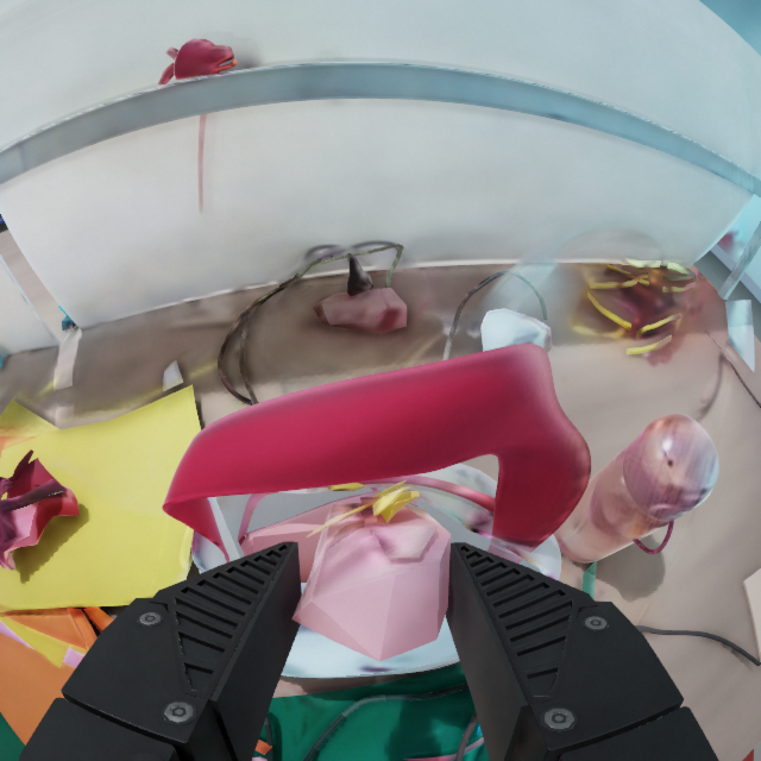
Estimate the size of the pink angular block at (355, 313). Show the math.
Real span ≈ 10.8 cm
Endpoints: (318, 318), (406, 307)
Span in pixels = √((406 - 318)² + (318 - 307)²) = 89 px
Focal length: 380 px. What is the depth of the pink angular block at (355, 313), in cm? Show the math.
Depth = focal length × real span / span in pixels = 380 × 10.8 / 89 = 46.1 cm
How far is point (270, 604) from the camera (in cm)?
7.3
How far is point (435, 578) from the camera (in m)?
0.081
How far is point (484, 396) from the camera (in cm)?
14.8
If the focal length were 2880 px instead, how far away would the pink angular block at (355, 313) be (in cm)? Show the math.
Depth = focal length × real span / span in pixels = 2880 × 10.8 / 89 = 349.5 cm
